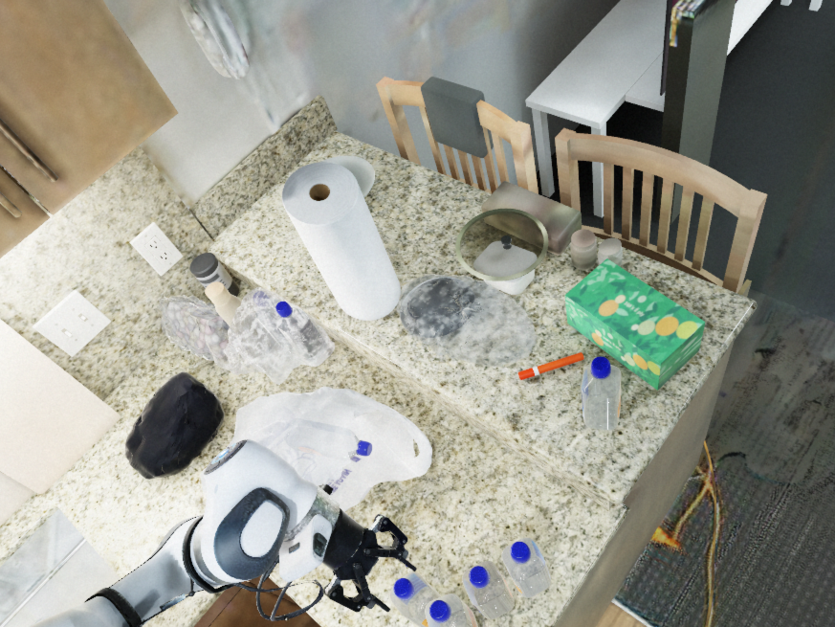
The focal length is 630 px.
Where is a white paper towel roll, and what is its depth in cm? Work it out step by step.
Location: (318, 209)
Edges: (306, 165), (382, 317)
Apparent span = sqrt((382 - 306)**2 + (317 - 165)**2) = 170 px
Real span ~ 33.7 cm
Distance = focal length * real span / apparent span = 630 * 33.7 / 170 = 124.9 cm
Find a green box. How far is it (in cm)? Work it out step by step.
Location: (623, 302)
Edges: (580, 281), (687, 361)
Apparent span = sqrt((687 - 580)**2 + (361 - 281)**2) = 134 px
Real span ~ 24.2 cm
Distance = focal length * real span / apparent span = 630 * 24.2 / 134 = 113.8 cm
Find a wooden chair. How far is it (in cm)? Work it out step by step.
Location: (711, 178)
Edges: (556, 162), (754, 242)
Apparent span = sqrt((754 - 556)**2 + (242 - 162)**2) = 214 px
Real span ~ 47.4 cm
Distance = focal length * real span / apparent span = 630 * 47.4 / 214 = 139.5 cm
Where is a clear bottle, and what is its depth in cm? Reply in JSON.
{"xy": [464, 624], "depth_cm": 99.0}
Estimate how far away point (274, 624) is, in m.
1.518
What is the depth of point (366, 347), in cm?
133.3
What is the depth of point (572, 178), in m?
1.509
